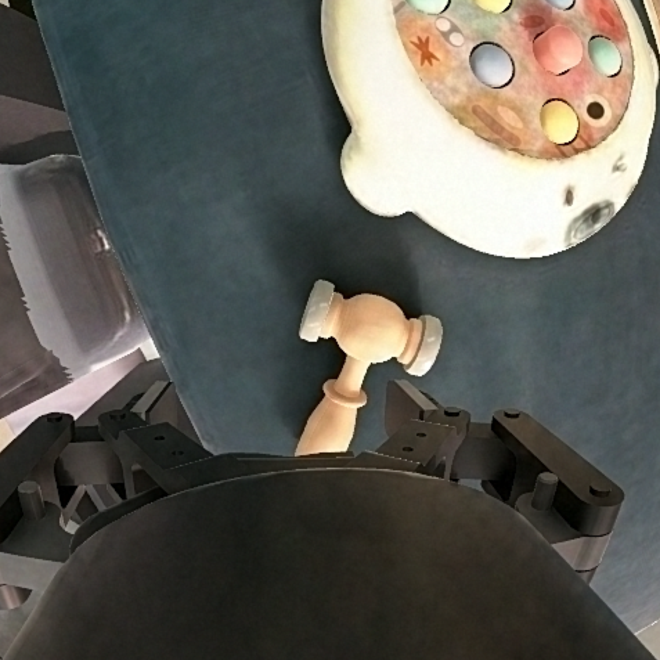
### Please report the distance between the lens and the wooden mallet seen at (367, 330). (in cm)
Approx. 21.4cm.

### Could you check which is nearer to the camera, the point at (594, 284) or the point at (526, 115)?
The point at (526, 115).

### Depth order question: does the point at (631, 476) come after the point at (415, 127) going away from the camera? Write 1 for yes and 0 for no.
1

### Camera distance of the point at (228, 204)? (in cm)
Approx. 22.9cm.

